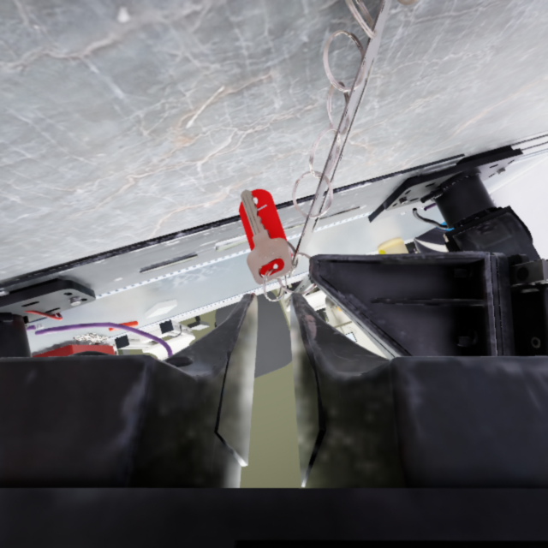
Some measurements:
| fingertips to point column 48, row 265 along approach axis (centimetres) | 10.7 |
| point column 81, row 46 sideways distance from gripper (centimetres; use signs: + is right) | -7.7 |
| point column 48, row 265 L/R of the gripper | left |
| fingertip-to-point column 286, row 14 distance (centimetres) | 12.7 |
| TCP to point column 81, row 46 along tool axis (centimetres) | 6.8 |
